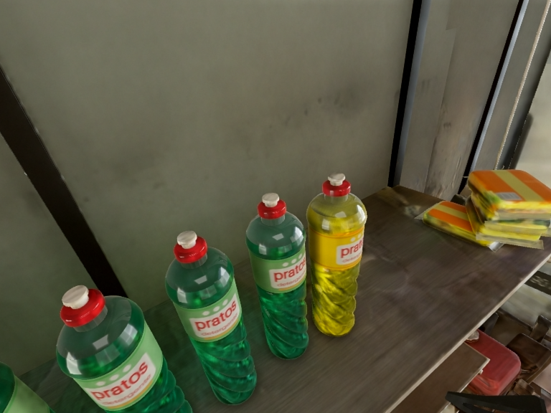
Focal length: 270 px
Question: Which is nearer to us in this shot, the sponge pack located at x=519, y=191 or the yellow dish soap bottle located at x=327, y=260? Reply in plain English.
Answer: The nearer one is the yellow dish soap bottle.

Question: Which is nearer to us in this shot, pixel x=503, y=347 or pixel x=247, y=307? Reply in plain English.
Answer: The nearer one is pixel x=247, y=307.

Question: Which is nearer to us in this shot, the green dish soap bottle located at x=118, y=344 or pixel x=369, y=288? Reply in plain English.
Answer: The nearer one is the green dish soap bottle located at x=118, y=344.

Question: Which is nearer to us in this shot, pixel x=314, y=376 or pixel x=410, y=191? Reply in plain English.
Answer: The nearer one is pixel x=314, y=376.

